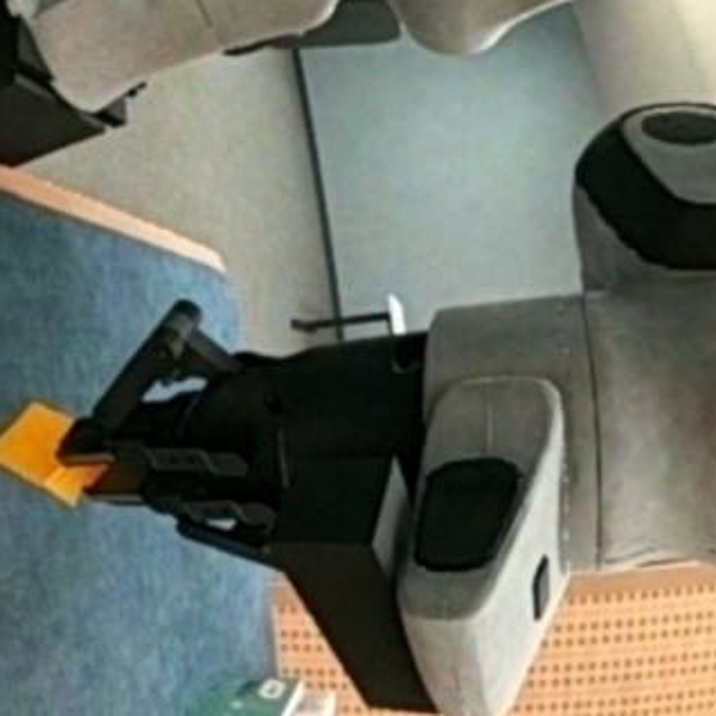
Q1. How far off is the spot at pixel (674, 674) from whoever took this picture, in m? No need to be exact.
A1. Roughly 0.75 meters from the viewpoint.

Q2. How far off is the spot at pixel (692, 575) from whoever took this picture, in m? No need to be exact.
A2. Roughly 0.77 meters from the viewpoint.

Q3. How far off is the spot at pixel (611, 269) from whoever took this picture, in m? No need to be exact.
A3. Roughly 0.20 meters from the viewpoint.

Q4. How far off is the spot at pixel (694, 586) from whoever took this picture, in m? No need to be exact.
A4. Roughly 0.76 meters from the viewpoint.

Q5. How far off is the spot at pixel (383, 377) from whoever took this picture, in m? No need to be exact.
A5. Roughly 0.18 meters from the viewpoint.

Q6. How far off is the spot at pixel (674, 647) from whoever took this picture, in m? No need to be exact.
A6. Roughly 0.76 meters from the viewpoint.

Q7. Depth to the spot at pixel (329, 584), please. (Unit: m) No need to be exact.
A7. Somewhere near 0.13 meters.

Q8. how far between the spot at pixel (674, 674) and the spot at pixel (694, 586)
(Unit: m) No need to be exact.
A8. It comes to 0.14 meters.

